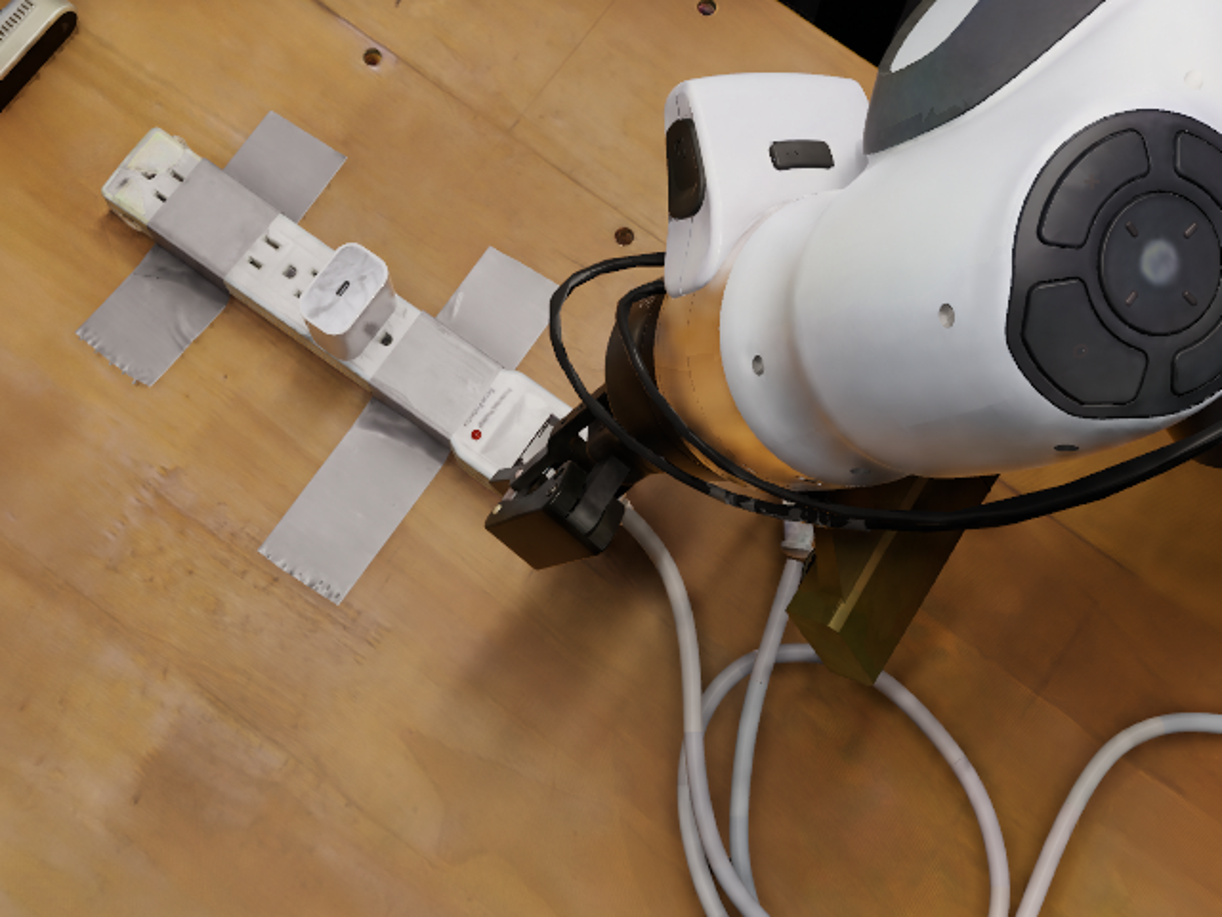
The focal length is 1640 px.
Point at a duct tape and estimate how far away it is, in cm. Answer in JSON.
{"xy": [312, 535], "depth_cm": 77.6}
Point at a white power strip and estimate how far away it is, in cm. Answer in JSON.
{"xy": [277, 270], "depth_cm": 77.7}
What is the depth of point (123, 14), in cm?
83.5
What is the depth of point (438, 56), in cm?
83.4
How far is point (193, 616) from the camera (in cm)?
76.8
